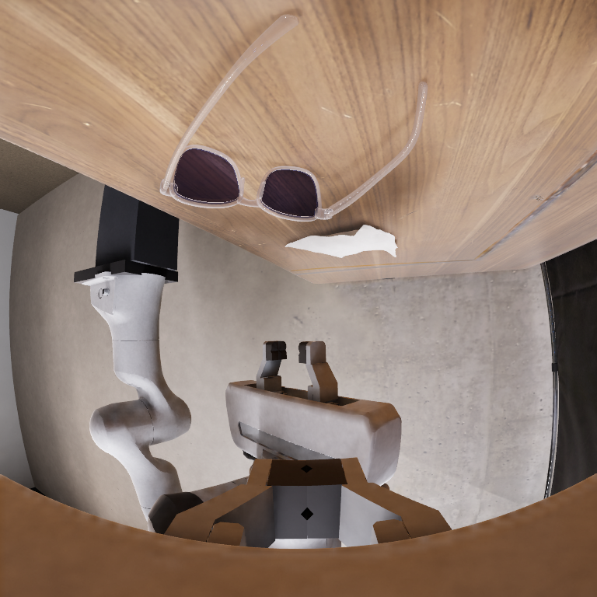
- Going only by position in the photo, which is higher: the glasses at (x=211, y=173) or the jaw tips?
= the glasses at (x=211, y=173)
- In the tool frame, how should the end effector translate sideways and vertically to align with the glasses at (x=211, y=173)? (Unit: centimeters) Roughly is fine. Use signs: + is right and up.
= -7, 15
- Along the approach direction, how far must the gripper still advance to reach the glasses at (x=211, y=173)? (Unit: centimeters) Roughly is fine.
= 13
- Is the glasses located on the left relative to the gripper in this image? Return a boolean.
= true
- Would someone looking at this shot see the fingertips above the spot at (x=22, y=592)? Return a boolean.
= true
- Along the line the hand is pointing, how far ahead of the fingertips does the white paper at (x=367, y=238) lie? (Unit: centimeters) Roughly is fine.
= 40
